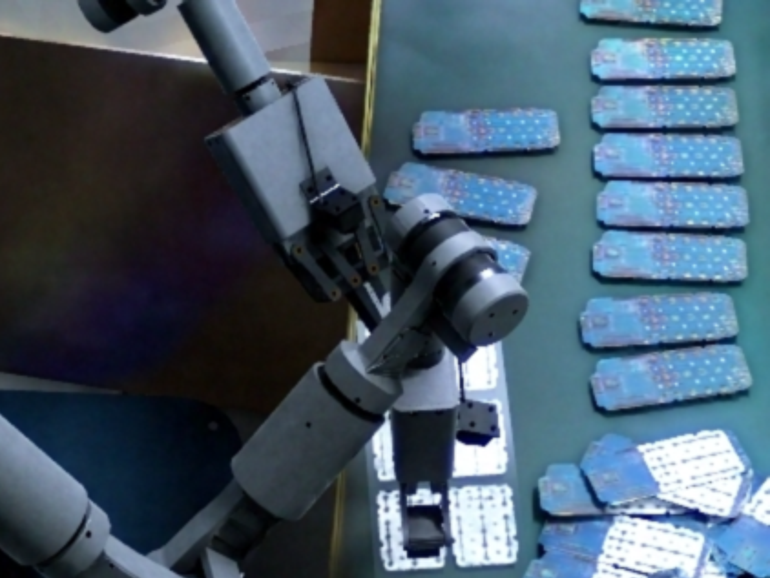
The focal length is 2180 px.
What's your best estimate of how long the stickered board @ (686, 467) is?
~0.12 m
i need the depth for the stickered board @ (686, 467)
~1.65 m
